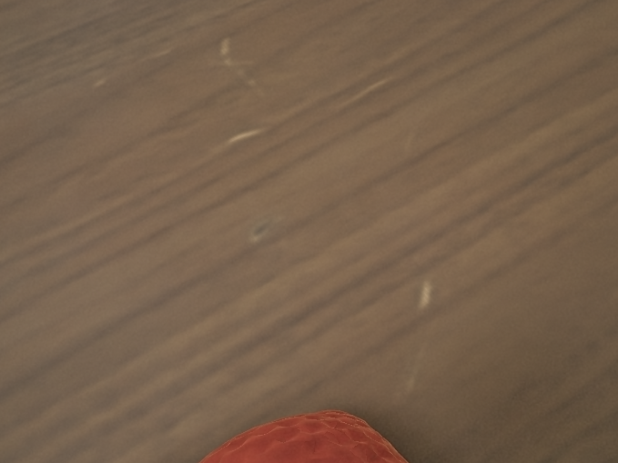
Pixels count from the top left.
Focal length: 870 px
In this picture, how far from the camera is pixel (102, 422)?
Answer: That's 158 millimetres.
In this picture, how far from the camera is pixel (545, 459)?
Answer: That's 155 millimetres.
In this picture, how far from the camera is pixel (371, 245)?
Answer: That's 177 millimetres.
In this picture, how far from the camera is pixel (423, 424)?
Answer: That's 158 millimetres.
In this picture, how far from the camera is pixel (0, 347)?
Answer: That's 165 millimetres.
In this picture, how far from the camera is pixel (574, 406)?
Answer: That's 160 millimetres.
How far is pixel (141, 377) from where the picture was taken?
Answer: The depth is 162 millimetres.
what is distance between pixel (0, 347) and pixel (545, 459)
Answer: The distance is about 102 millimetres.
